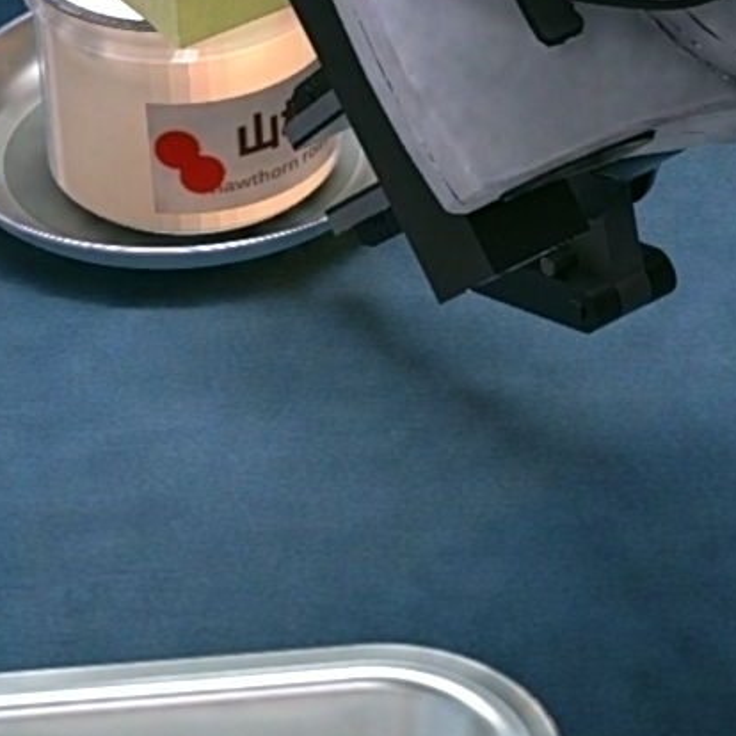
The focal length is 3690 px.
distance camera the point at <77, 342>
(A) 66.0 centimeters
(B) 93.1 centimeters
(B)
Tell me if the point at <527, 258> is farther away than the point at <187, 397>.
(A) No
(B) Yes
(A)
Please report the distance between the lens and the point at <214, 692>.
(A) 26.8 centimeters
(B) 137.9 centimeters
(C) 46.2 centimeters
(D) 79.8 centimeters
(D)
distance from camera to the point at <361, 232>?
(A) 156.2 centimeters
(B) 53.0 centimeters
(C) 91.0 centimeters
(C)
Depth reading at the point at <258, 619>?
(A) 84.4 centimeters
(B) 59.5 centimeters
(A)
